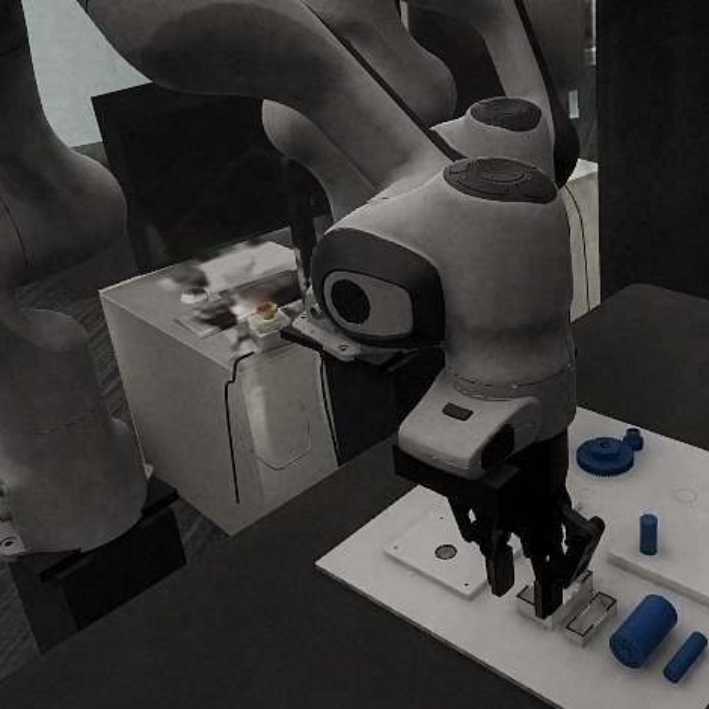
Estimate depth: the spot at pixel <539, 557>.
27.4 inches.
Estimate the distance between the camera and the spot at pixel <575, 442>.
43.0 inches.
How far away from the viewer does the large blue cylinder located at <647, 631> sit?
31.2 inches.
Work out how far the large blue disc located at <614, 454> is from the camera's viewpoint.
40.7 inches.
